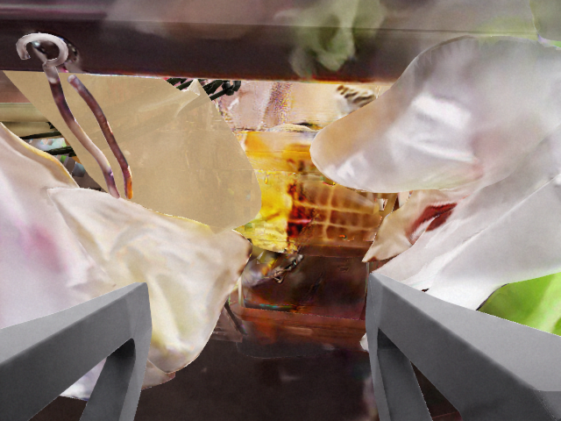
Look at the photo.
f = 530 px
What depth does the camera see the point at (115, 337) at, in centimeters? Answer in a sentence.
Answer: The distance from the camera to the point at (115, 337) is 10 centimeters.
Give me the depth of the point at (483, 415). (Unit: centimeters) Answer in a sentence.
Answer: From where the picture was taken, the point at (483, 415) is about 6 centimeters away.
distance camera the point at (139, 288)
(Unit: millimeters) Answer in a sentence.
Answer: The point at (139, 288) is at a depth of 119 millimeters.
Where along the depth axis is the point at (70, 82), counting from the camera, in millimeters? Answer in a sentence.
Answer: The point at (70, 82) lies at roughly 273 millimeters from the camera.
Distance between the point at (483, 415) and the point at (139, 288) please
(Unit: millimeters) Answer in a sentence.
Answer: distance from the point at (483, 415) to the point at (139, 288) is roughly 80 millimeters
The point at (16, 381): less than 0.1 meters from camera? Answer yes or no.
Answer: yes
